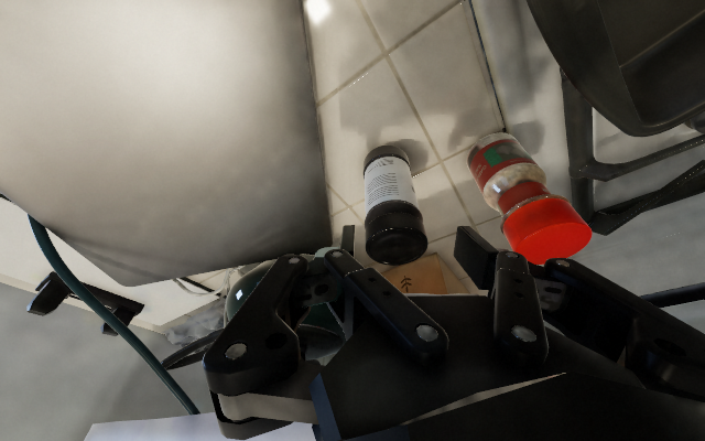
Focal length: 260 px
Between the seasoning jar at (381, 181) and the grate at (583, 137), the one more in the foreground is the seasoning jar.
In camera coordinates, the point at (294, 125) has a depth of 0.208 m.
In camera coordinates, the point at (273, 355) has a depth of 0.066 m.
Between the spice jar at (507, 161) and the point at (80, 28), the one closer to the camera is the point at (80, 28).
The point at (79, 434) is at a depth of 0.440 m.
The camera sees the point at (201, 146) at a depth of 0.203 m.
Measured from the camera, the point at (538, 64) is 0.202 m away.
